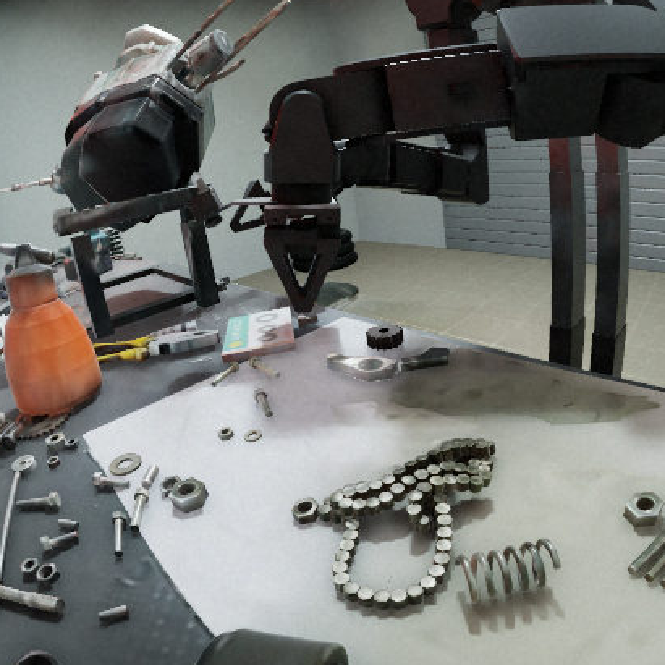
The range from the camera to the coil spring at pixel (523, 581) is 142 millimeters.
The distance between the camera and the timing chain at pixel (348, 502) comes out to 205 millimeters.
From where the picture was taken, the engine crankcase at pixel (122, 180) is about 513 millimeters away.
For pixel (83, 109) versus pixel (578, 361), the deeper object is pixel (578, 361).
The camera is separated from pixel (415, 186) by 711 millimeters.
